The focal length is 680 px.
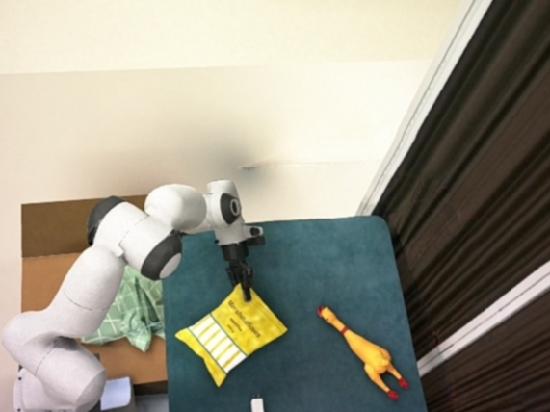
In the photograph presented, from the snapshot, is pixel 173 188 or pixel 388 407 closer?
pixel 173 188

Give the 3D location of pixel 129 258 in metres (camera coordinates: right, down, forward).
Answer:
(-0.301, 0.109, 1.425)

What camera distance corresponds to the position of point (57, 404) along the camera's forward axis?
170.5cm

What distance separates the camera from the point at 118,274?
1400mm

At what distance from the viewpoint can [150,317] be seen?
211.4 cm

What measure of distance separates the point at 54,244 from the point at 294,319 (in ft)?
2.684

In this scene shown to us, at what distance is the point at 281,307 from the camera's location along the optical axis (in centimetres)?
199.5

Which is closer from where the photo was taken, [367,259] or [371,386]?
[371,386]

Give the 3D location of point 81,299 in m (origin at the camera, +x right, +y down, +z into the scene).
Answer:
(-0.390, 0.189, 1.390)

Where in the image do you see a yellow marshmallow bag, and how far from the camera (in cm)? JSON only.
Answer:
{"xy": [221, 330], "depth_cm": 186.2}

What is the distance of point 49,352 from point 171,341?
0.488 m

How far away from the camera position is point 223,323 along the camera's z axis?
1.872m

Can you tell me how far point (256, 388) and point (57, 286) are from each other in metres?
0.729

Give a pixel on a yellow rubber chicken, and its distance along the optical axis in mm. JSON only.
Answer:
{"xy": [376, 361], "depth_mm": 1901}

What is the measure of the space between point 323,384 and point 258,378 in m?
0.183

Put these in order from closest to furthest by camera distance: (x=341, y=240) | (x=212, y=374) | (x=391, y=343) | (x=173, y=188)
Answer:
(x=173, y=188) → (x=212, y=374) → (x=391, y=343) → (x=341, y=240)

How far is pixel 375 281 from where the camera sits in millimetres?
2065

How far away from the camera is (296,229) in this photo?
211.3 cm

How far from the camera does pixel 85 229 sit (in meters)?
2.235
